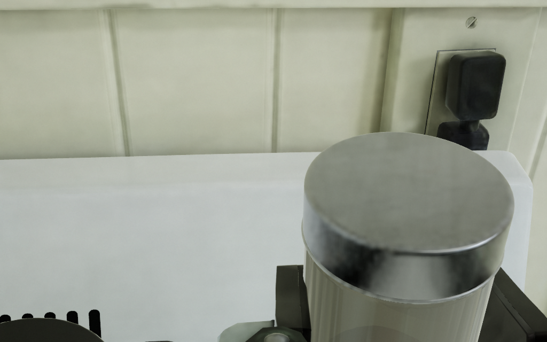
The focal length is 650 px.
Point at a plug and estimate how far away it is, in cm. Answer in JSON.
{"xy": [472, 104], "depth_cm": 34.0}
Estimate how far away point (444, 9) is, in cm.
33.5
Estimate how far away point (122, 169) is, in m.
0.33
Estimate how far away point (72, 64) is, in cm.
33.4
